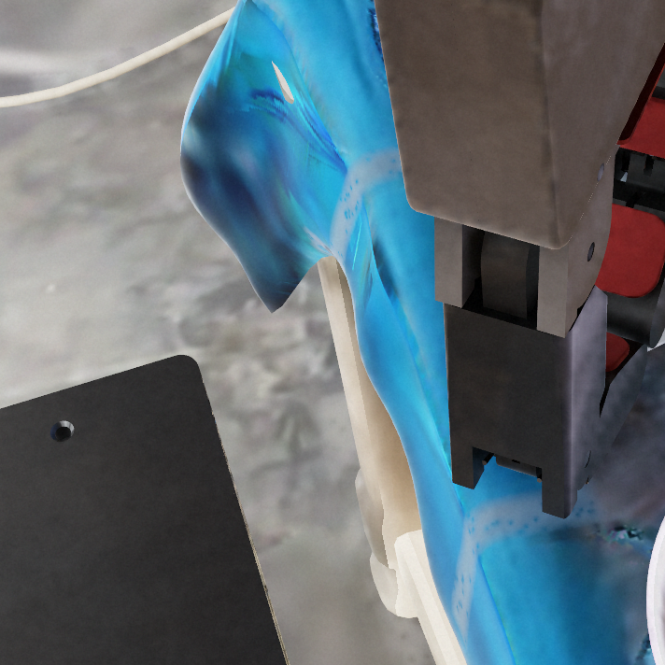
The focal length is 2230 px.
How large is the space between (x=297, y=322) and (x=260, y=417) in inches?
2.85

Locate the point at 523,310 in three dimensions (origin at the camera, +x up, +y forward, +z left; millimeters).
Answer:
(6, 656, -56)

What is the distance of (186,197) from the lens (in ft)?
4.860

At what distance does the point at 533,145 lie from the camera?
0.572 metres

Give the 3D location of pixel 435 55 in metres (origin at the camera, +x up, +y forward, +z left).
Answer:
(0.070, 0.560, -0.026)

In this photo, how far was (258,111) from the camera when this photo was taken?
37.01 inches

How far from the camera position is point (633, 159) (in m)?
0.779

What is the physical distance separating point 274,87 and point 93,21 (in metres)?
0.684

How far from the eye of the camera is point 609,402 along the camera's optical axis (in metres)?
0.735

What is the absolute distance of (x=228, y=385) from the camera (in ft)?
4.575

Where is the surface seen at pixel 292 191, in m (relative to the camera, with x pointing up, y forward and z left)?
(0.058, 0.919, 0.016)

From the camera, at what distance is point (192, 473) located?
2.894 feet

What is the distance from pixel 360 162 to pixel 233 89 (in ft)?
0.371

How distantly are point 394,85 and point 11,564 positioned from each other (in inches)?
14.13

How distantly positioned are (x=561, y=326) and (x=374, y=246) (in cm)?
19.9

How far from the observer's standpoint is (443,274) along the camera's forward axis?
2.147ft

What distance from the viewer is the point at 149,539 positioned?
2.847ft
